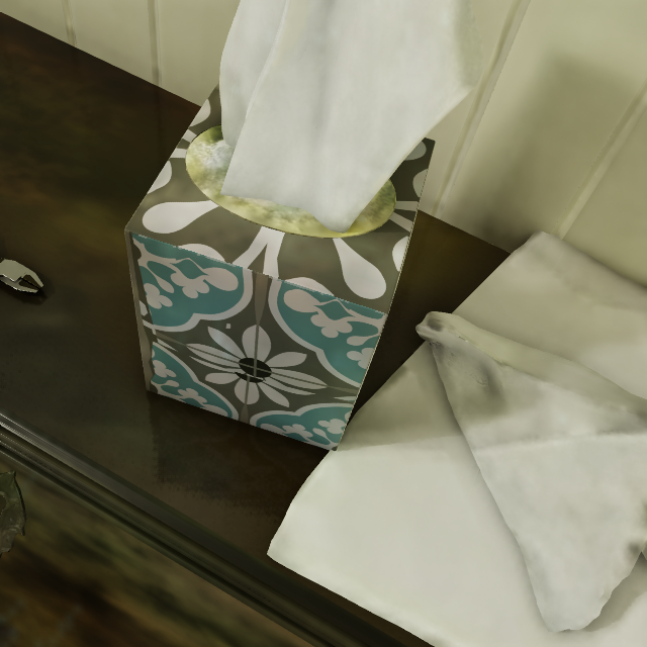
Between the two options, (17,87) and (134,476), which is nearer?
(134,476)

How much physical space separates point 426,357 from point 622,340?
0.443 feet

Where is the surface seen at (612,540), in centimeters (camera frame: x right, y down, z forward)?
(14.0, 10.5, 32.6)

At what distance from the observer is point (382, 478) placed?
35.7cm

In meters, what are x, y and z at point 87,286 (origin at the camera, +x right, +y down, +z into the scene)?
(-0.141, -0.022, 0.402)

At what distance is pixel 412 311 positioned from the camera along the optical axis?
42.7cm

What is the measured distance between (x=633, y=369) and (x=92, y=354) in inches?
12.89

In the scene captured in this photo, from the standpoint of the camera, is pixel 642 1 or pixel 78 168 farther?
pixel 78 168

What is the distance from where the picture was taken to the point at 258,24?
0.880 feet

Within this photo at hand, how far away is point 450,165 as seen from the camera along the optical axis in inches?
18.47

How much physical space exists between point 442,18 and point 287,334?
0.134 meters

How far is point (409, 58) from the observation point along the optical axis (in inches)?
9.23

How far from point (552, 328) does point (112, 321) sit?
0.274 metres

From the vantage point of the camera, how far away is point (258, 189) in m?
0.280

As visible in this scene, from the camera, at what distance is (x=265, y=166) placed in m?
0.274

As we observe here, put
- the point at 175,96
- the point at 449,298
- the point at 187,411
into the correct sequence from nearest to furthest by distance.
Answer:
the point at 187,411, the point at 449,298, the point at 175,96

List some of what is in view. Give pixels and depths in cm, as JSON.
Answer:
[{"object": "side cutters", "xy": [17, 275], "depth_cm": 38.9}, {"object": "crumpled white cloth", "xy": [543, 452], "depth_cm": 35.7}]

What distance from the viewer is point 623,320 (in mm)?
446
